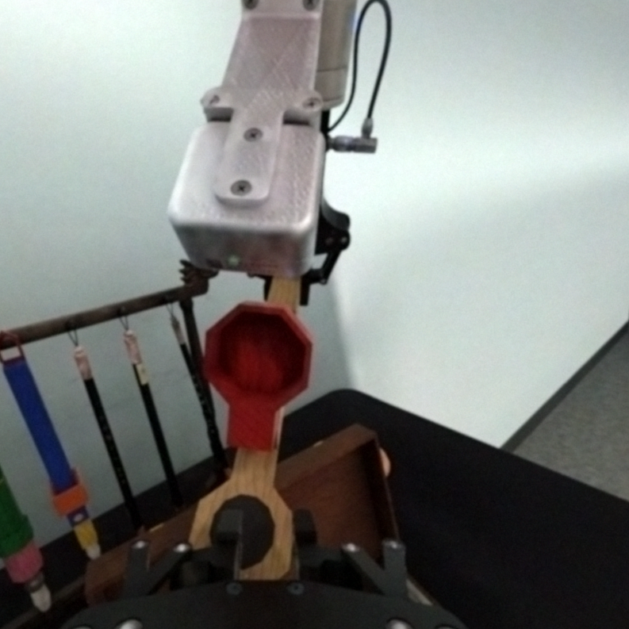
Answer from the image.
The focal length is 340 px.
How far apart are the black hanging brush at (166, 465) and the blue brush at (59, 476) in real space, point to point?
8.8 cm.

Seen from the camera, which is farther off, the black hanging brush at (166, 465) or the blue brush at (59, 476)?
The black hanging brush.

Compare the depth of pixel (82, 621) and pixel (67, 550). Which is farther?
Pixel (67, 550).

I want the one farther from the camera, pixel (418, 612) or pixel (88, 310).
Pixel (88, 310).

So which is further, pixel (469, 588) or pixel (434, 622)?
Pixel (469, 588).

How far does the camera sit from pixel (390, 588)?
9.5 cm.

